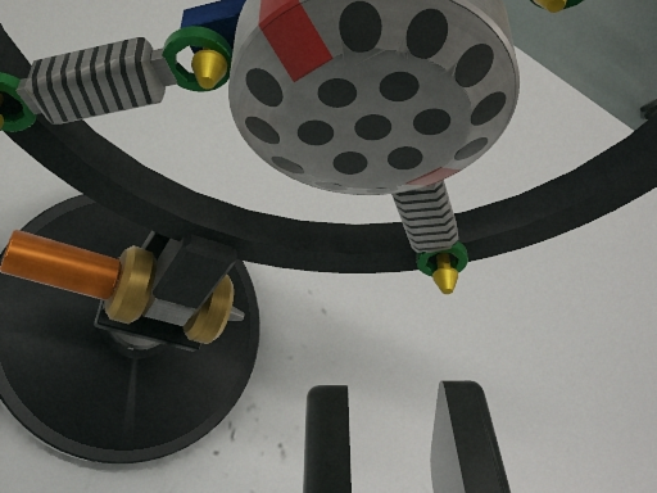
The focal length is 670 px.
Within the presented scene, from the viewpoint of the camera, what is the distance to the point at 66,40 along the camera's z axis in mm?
358

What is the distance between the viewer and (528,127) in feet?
1.716

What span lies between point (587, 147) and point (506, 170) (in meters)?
0.100

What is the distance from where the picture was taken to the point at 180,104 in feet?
1.251

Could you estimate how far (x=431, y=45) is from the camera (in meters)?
0.128

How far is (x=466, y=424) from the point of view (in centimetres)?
9.5

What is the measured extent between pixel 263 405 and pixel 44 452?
11.0cm

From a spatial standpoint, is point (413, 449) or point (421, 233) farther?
point (413, 449)

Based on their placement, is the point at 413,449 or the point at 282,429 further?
the point at 413,449

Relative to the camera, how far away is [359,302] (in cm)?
40.7

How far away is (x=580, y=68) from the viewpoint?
6.022ft

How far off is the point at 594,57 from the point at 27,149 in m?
1.942

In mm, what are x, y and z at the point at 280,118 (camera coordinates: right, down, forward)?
(-10, -27, 142)

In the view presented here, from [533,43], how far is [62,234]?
1676mm

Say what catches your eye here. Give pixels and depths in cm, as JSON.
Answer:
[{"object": "ring", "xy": [103, 171], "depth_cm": 21.0}, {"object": "spring", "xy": [95, 72], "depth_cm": 16.9}]

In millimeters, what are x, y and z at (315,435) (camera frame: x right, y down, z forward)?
(-2, 26, 94)

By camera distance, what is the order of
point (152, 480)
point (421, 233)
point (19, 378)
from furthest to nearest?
point (152, 480), point (19, 378), point (421, 233)

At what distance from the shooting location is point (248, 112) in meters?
0.146
